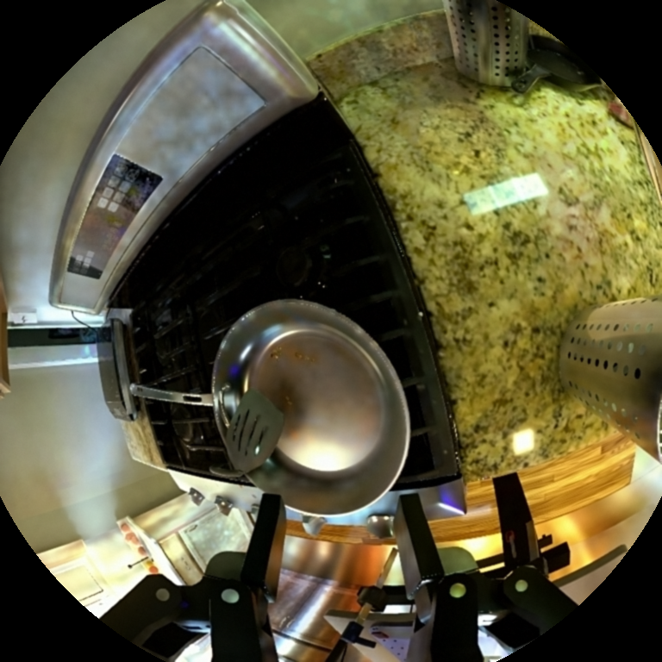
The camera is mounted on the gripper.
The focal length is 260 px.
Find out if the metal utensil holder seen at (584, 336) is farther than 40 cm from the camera No
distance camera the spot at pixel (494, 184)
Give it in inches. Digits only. 9.1
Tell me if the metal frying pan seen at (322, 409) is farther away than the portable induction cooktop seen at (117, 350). No
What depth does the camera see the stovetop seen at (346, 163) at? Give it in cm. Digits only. 29.6
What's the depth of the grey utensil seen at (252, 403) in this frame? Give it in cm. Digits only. 31.1
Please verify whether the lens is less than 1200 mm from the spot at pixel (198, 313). Yes
